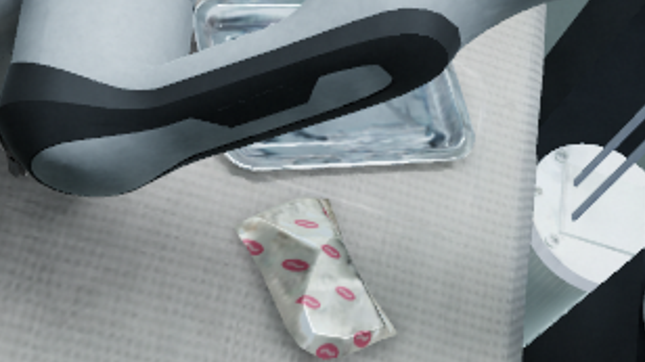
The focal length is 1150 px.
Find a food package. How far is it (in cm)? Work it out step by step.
Location: (310, 306)
Edges: (274, 301), (351, 261)
Apparent size = sqrt((351 - 274)^2 + (301 - 261)^2) = 87 px
Actual size ≈ 7.4 cm
Depth = focal length * actual size / apparent size = 1150 * 7.4 / 87 = 97.8 cm
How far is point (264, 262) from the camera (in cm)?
97.5
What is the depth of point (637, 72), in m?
1.439
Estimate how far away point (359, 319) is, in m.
0.956
